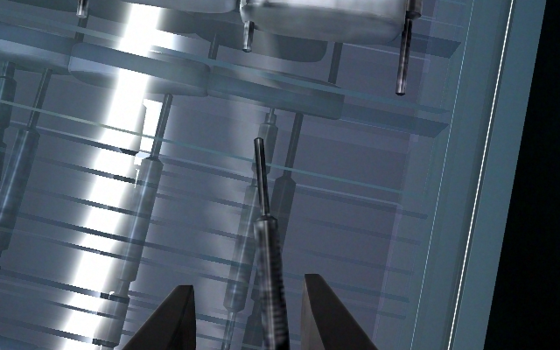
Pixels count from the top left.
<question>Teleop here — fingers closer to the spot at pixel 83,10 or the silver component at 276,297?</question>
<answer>the silver component at 276,297</answer>
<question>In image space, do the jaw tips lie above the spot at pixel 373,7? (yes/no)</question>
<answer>no</answer>
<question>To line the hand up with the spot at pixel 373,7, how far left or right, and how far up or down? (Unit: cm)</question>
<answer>2.7 centimetres right and 4.5 centimetres up</answer>
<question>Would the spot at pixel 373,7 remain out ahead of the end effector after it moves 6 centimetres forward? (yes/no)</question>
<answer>no</answer>
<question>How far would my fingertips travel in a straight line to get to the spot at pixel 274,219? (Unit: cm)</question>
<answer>2.4 centimetres</answer>
